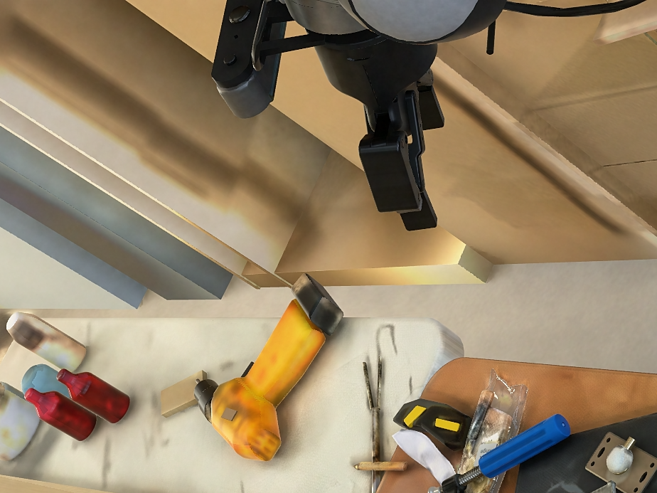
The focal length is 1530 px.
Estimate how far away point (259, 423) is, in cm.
183.5
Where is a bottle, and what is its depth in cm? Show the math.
Location: (54, 348)
Edges: (9, 318), (81, 362)
Size in pixels = √((81 − 9)² + (362 − 318)²) = 84 px
Actual size ≈ 13.4 cm
Distance from the camera = focal length × actual size ÷ size in pixels = 1530 × 13.4 ÷ 84 = 244.1 cm
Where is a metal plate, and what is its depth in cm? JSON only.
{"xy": [624, 454], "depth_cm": 134.5}
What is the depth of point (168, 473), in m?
2.037
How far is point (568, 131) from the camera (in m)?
2.409
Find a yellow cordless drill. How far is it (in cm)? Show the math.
Location: (257, 393)
Edges: (219, 433), (342, 311)
Size in pixels = √((342 − 219)² + (433 − 311)²) = 173 px
Actual size ≈ 21.6 cm
Distance from the camera = focal length × actual size ÷ size in pixels = 1530 × 21.6 ÷ 173 = 191.0 cm
